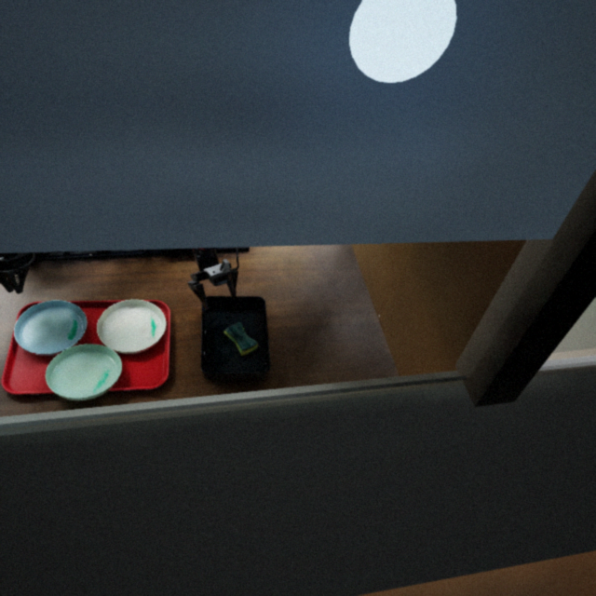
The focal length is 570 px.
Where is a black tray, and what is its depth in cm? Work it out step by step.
Pixel: (229, 366)
Edge pixels: (201, 338), (267, 338)
Size in pixels = 267 - 201 = 66 px
Real size ~ 18.5 cm
Depth = focal length * real size / size in pixels = 570 * 18.5 / 66 = 159.8 cm
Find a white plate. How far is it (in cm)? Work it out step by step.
Pixel: (120, 325)
Edge pixels: (96, 326), (165, 326)
Size in pixels = 165 - 96 = 69 px
Real size ~ 18.4 cm
Depth = focal length * real size / size in pixels = 570 * 18.4 / 69 = 152.0 cm
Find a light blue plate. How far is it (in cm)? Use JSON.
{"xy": [61, 319], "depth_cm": 158.9}
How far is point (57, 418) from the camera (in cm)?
99.1
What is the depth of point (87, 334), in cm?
157.1
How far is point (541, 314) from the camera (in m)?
0.922
